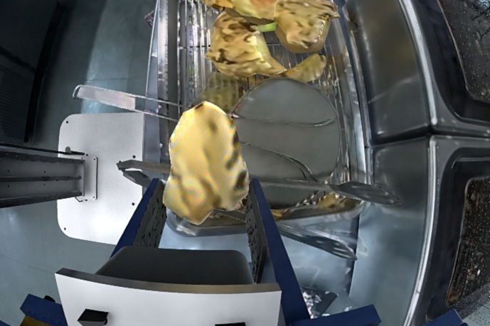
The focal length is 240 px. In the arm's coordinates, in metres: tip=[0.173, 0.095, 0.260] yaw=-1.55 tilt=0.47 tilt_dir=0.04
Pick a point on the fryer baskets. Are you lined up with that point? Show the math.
Fryer baskets: pixel (472, 39)
Going straight down, the gripper lands at: (213, 182)
Error right in the image: about 0.395 m
Error up in the image: about 0.200 m
Image right, in the arm's axes = (cos(yaw), sin(yaw)) = (cos(-1.55), sin(-1.55)) = (0.021, -1.000)
Image up, in the arm's axes = (-sin(yaw), cos(yaw)) = (1.000, 0.021)
Move = error right * image right + error up * image up = 0.395 * (0.021, -1.000) + 0.200 * (1.000, 0.021) = (0.208, -0.391) m
Target = tip + move = (0.173, 0.095) + (0.208, -0.391) = (0.381, -0.296) m
Distance to move = sqrt(0.208^2 + (-0.391)^2) = 0.443 m
Lined up (within 0.02 m)? 0.443 >= 0.02, so no
